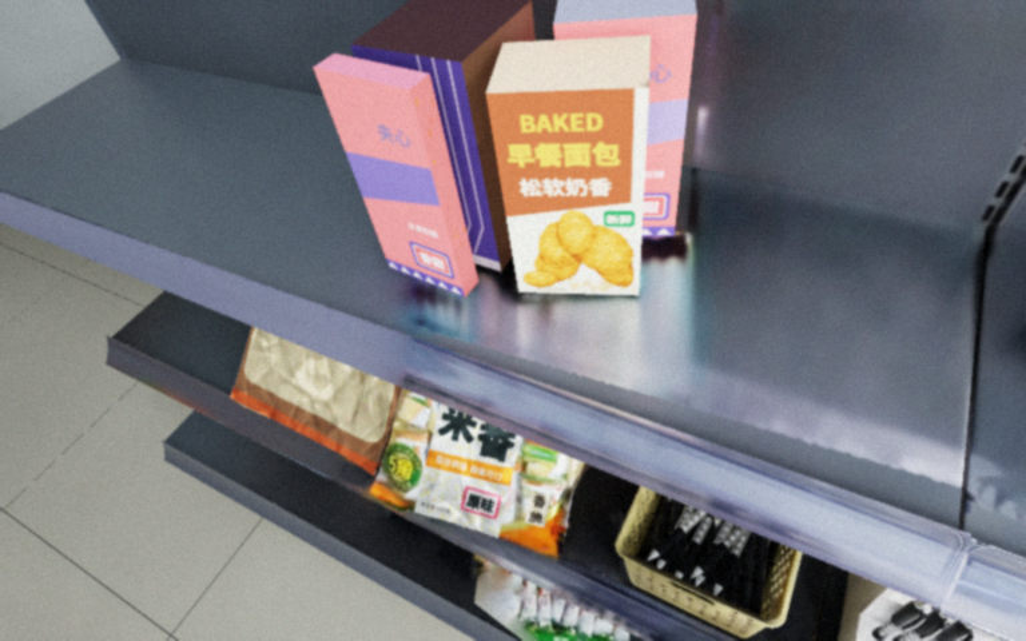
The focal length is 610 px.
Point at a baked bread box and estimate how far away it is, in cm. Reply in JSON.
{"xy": [567, 225], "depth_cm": 47.3}
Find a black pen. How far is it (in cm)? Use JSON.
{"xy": [759, 562], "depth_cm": 67.6}
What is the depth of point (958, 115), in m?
0.481
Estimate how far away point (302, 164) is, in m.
0.721
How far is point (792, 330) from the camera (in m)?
0.480
